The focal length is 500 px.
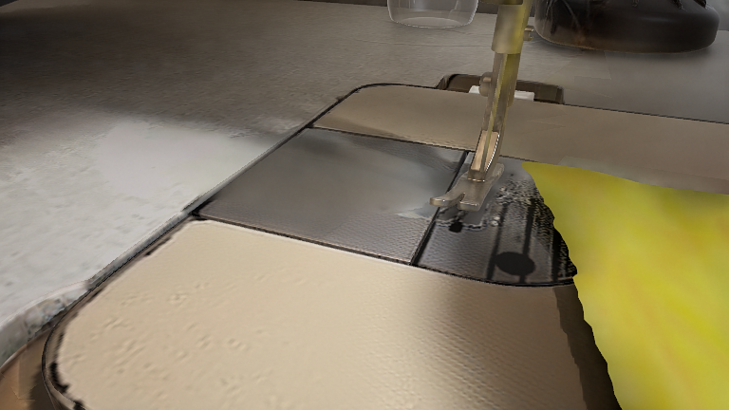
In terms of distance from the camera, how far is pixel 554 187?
0.126m

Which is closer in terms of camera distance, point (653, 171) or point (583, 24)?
point (653, 171)

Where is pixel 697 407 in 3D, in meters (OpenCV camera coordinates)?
(0.047, 0.029, 0.070)

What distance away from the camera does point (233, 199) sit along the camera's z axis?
13.0 centimetres

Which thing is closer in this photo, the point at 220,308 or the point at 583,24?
the point at 220,308

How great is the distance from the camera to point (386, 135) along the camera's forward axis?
0.171 m

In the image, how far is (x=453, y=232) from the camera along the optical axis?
11.8 centimetres

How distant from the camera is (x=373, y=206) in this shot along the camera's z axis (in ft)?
0.421

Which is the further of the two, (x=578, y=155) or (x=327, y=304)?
(x=578, y=155)

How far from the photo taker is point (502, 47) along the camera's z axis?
108 mm

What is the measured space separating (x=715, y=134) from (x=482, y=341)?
0.146m

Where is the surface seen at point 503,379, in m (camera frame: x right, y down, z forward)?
(0.023, 0.028, 0.080)

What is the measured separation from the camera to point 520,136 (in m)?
0.172

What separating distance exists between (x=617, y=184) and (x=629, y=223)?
0.019m

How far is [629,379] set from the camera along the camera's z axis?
7.5 cm

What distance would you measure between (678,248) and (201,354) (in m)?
0.098

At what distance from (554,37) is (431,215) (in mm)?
225

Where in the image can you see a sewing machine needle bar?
(503, 40)
